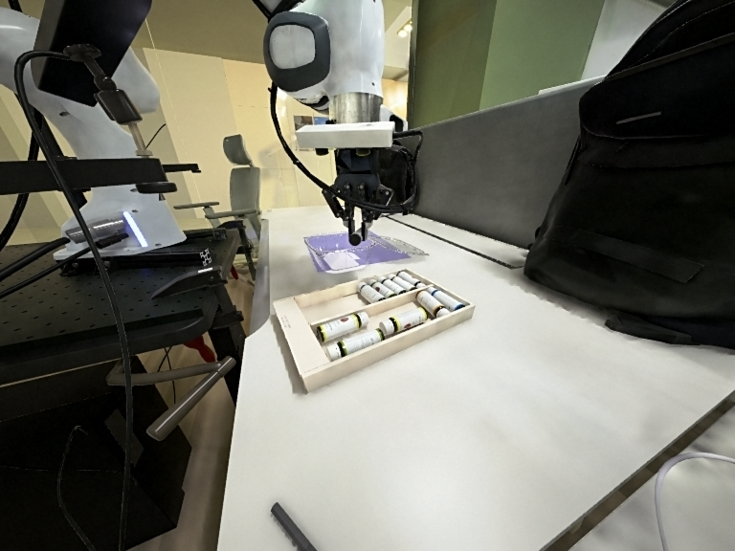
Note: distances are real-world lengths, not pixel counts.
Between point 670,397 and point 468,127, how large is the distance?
883 millimetres

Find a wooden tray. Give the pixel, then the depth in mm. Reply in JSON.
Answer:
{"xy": [314, 310], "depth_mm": 405}

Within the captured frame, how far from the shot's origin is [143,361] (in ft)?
4.12

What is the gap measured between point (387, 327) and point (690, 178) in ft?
1.55

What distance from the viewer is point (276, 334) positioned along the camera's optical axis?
0.35 m

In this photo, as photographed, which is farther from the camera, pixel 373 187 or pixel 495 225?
pixel 495 225

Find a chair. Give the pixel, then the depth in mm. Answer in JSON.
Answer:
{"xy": [244, 195], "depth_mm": 1926}

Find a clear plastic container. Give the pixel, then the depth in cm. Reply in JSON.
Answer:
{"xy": [328, 246], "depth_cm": 66.6}

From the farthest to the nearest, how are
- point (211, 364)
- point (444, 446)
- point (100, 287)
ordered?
point (100, 287) > point (211, 364) > point (444, 446)

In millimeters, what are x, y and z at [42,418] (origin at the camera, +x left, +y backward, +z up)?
(688, -483, -303)

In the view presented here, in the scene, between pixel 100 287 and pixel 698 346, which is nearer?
pixel 698 346

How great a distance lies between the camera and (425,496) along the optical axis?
17.6 centimetres

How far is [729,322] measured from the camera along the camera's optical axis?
31.1 cm

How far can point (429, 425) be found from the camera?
0.23m

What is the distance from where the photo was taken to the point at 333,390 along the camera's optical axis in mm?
261

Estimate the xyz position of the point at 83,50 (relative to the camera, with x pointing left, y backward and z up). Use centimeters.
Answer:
(23.6, -19.0, 18.7)

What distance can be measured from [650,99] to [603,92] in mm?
69

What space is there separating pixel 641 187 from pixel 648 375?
0.946 ft

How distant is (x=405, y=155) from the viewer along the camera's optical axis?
113.9cm

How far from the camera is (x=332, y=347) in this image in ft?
0.94
